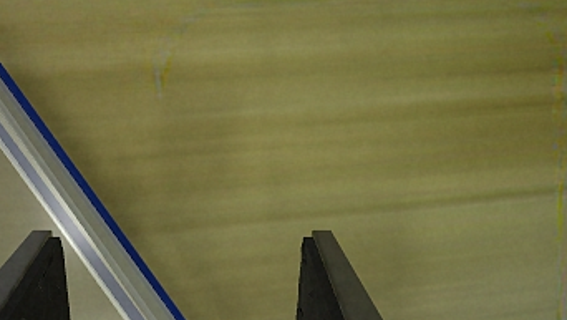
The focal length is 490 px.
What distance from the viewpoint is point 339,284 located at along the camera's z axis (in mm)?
85

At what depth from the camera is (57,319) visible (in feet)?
0.301

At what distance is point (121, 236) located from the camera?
0.152 m

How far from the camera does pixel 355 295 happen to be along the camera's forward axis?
0.269ft

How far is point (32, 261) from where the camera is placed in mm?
84

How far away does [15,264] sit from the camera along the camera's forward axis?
0.082m

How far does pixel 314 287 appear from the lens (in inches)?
3.50

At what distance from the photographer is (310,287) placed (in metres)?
0.092

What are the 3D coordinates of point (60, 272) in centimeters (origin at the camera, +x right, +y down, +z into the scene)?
(-4.5, 2.3, 9.3)

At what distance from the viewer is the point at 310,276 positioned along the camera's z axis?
0.091m
